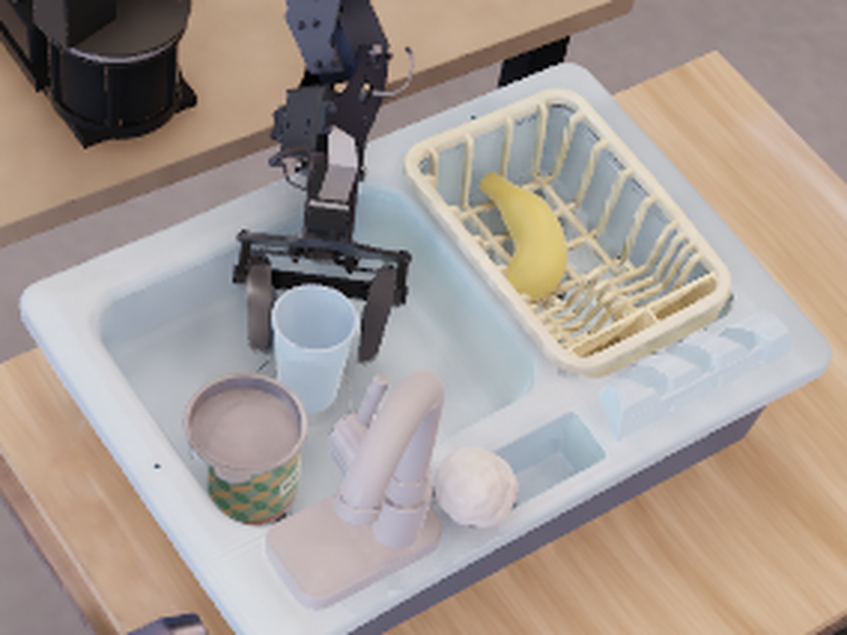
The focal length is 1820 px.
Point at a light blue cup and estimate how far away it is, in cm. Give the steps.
Location: (326, 332)
Edge pixels: (314, 286), (314, 414)
Apparent size = 414 - 286 = 128 px
Physical size ≈ 7.5 cm
Distance = focal length * physical size / apparent size = 1820 * 7.5 / 128 = 106.6 cm
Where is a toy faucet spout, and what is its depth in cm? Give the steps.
Location: (416, 403)
Edge pixels: (366, 524), (438, 379)
Apparent size = sqrt((438 - 366)^2 + (524 - 379)^2) = 162 px
Physical size ≈ 7.6 cm
Distance = focal length * physical size / apparent size = 1820 * 7.6 / 162 = 85.4 cm
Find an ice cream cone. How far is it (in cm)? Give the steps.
Location: (469, 502)
Edge pixels: (435, 468), (512, 506)
Apparent size = sqrt((512 - 435)^2 + (506 - 468)^2) = 86 px
Physical size ≈ 4.7 cm
Distance = focal length * physical size / apparent size = 1820 * 4.7 / 86 = 99.5 cm
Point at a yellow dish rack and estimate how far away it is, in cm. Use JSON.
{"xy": [702, 308], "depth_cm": 105.4}
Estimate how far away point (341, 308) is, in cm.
102.6
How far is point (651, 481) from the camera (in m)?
1.083
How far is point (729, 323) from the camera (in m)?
1.062
